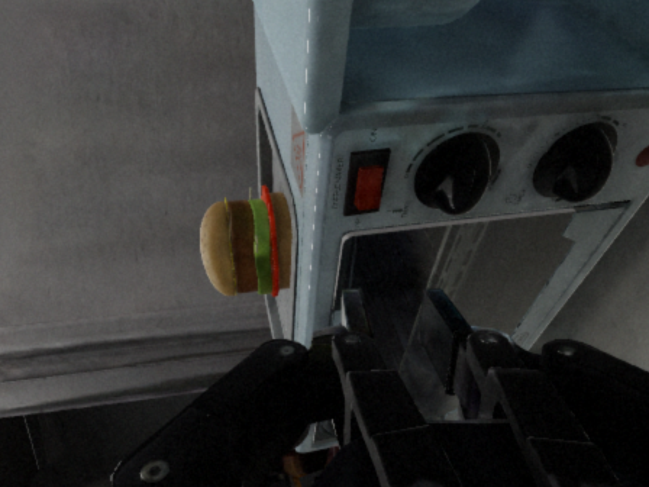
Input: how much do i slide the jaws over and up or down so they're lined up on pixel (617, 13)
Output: right by 118 millimeters, up by 117 millimeters
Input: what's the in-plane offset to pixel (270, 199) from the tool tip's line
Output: left by 55 millimeters, up by 16 millimeters
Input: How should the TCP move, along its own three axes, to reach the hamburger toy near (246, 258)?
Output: left by 69 millimeters, down by 19 millimeters, forward by 122 millimeters
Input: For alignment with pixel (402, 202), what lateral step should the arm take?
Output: right by 10 millimeters
